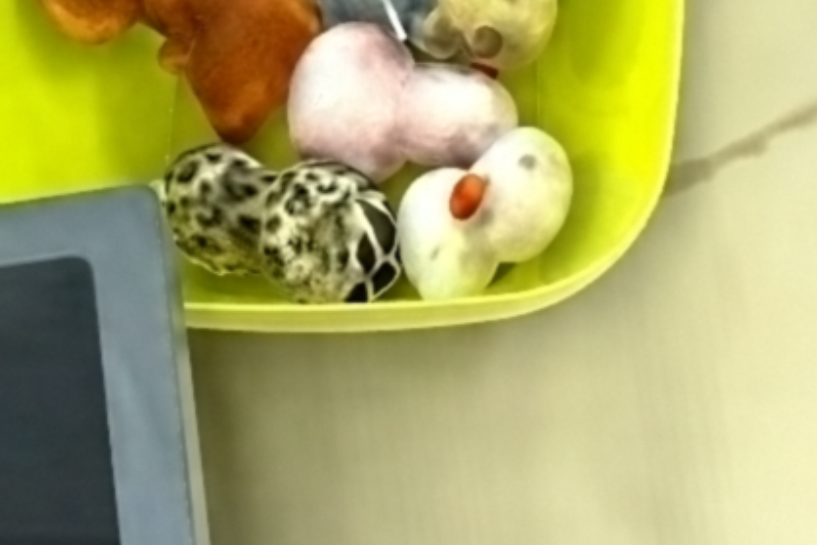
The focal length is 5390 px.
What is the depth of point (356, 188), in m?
1.474
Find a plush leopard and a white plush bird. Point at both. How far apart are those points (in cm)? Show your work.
Plush leopard: pixel (343, 256), depth ≈ 146.6 cm
White plush bird: pixel (444, 215), depth ≈ 146.8 cm
Gap across the image ≈ 3.0 cm
Depth gap = 146.8 - 146.6 = 0.2 cm
Straight-line distance = √(gap across the image² + depth gap²) = √(3.0² + 0.2²) = 3.0 cm
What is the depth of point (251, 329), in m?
1.442
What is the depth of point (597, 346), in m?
1.502
